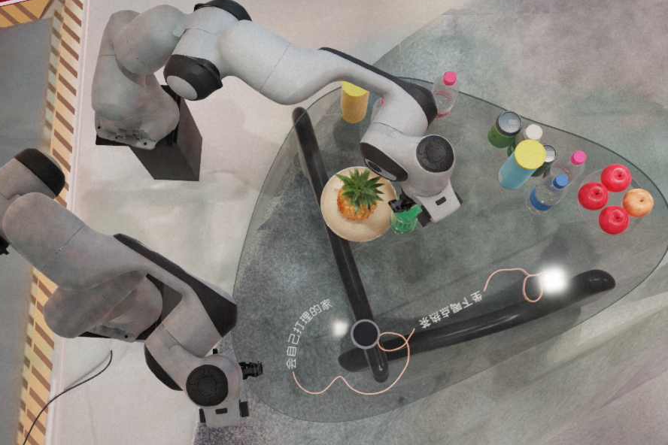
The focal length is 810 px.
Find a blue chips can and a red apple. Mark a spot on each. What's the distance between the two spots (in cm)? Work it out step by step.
Blue chips can: pixel (527, 150), depth ~ 186.1 cm
Red apple: pixel (610, 216), depth ~ 194.3 cm
Offset across the image ~ 27.1 cm
Depth offset = 194.3 - 186.1 = 8.2 cm
Distance = sqrt(offset across the image**2 + depth offset**2) = sqrt(27.1**2 + 8.2**2) = 28.3 cm
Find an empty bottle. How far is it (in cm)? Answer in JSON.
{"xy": [558, 188], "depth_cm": 182.7}
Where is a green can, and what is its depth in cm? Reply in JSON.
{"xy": [499, 139], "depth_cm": 201.0}
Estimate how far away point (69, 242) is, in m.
1.328
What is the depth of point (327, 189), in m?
2.056
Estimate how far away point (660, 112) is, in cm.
247.5
